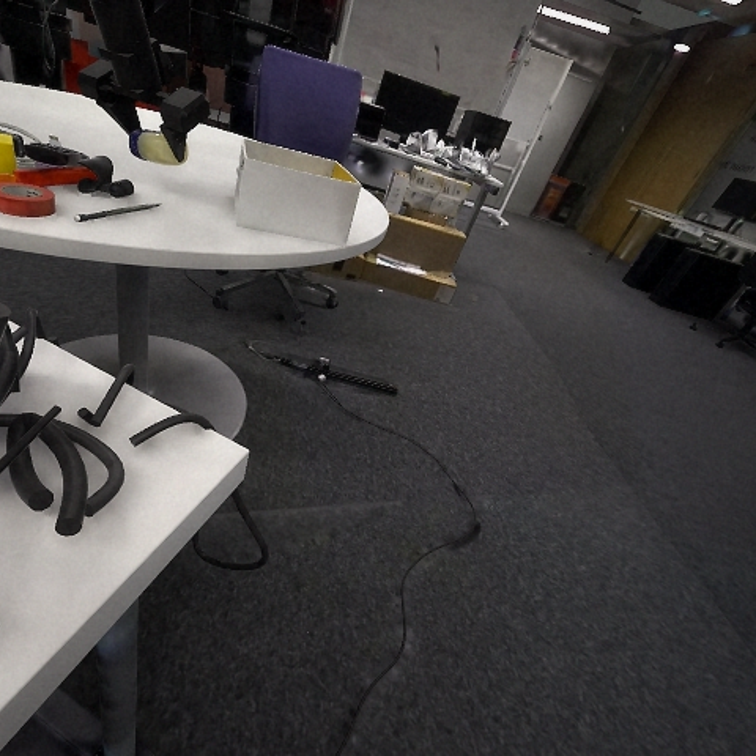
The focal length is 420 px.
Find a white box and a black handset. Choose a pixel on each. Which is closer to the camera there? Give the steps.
White box: at (277, 197), depth ≈ 62.9 cm
Black handset: at (35, 153), depth ≈ 53.8 cm
Depths: 53.8 < 62.9
Closer to the camera: black handset
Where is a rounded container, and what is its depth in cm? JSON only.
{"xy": [140, 142], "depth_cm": 62.8}
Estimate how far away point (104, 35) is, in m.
0.512
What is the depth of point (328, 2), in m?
1.915
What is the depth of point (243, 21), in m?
1.964
